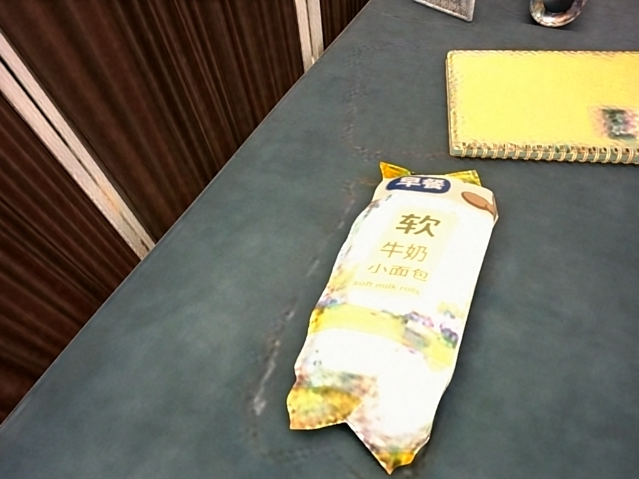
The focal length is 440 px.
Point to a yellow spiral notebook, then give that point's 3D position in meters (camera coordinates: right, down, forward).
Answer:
(539,93), at (0.214, -0.142, 0.427)

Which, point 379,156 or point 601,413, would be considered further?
point 379,156

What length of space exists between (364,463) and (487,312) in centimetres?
13.7

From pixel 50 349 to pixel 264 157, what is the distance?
44.9 centimetres

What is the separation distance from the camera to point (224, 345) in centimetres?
32.8

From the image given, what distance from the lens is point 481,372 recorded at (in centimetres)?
30.2

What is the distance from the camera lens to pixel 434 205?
326 millimetres

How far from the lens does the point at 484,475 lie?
0.269 m

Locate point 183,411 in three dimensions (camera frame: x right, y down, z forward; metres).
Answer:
(-0.094, 0.119, 0.304)

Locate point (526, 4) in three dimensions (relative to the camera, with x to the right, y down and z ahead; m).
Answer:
(0.247, -0.282, 0.526)

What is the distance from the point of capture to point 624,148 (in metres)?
0.383

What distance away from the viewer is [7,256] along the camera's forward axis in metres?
0.564

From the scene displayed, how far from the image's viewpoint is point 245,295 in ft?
1.143

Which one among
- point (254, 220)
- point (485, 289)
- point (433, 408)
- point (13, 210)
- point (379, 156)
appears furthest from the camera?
point (13, 210)

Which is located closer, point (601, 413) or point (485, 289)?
point (601, 413)

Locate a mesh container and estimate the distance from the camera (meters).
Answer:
[471,2], 0.494 meters

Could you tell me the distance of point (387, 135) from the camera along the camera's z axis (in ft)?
1.407

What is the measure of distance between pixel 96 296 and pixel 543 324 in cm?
71.4
